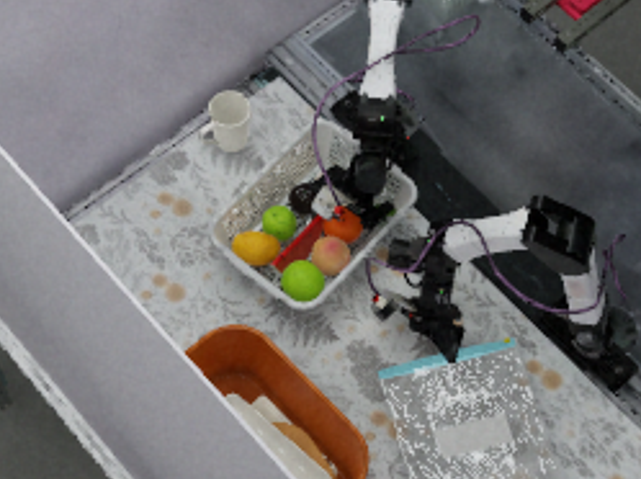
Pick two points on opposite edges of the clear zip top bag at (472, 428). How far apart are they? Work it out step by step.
Actual span ≈ 26.3 cm
Endpoints: (402, 449), (537, 409)
Apparent span = √((537 - 402)² + (449 - 409)²) = 141 px
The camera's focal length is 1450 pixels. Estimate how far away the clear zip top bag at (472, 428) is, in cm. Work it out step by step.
Distance = focal length · actual span / apparent span = 1450 · 26.3 / 141 = 270.5 cm
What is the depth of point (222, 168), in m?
2.903
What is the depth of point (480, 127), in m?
2.975
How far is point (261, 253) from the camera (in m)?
2.743
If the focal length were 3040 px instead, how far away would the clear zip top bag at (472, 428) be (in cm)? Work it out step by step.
Distance = focal length · actual span / apparent span = 3040 · 26.3 / 141 = 567.0 cm
